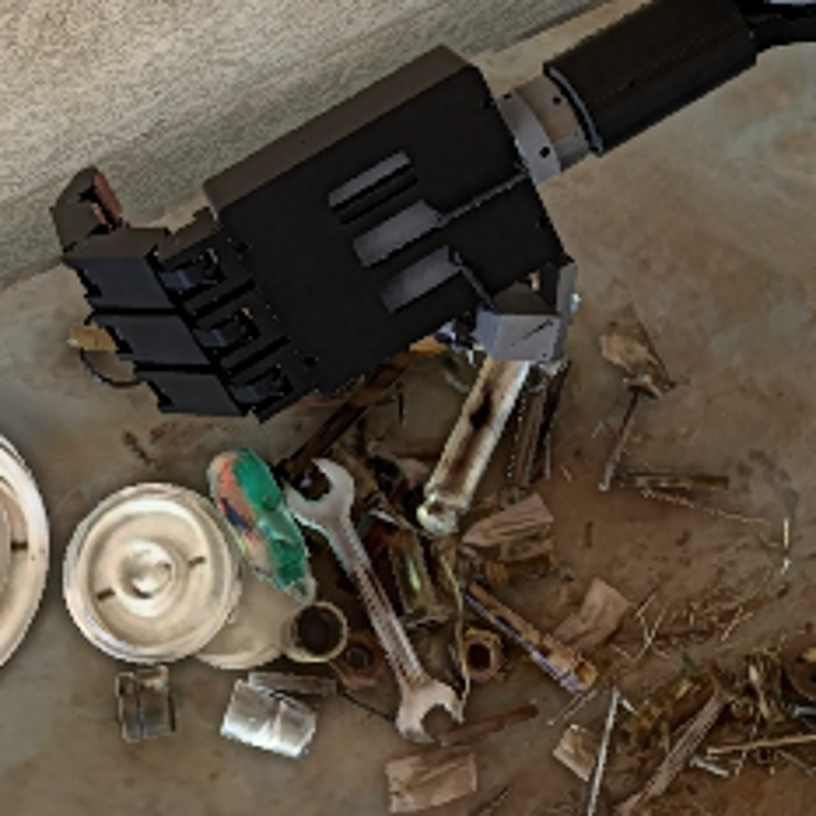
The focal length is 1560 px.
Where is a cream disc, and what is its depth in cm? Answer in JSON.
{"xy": [155, 565], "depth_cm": 80.8}
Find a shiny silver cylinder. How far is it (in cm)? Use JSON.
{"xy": [253, 716], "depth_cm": 77.4}
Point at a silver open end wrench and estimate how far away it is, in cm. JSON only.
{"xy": [415, 695], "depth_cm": 80.7}
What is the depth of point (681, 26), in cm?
69.4
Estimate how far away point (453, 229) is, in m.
0.699
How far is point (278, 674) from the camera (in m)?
0.806
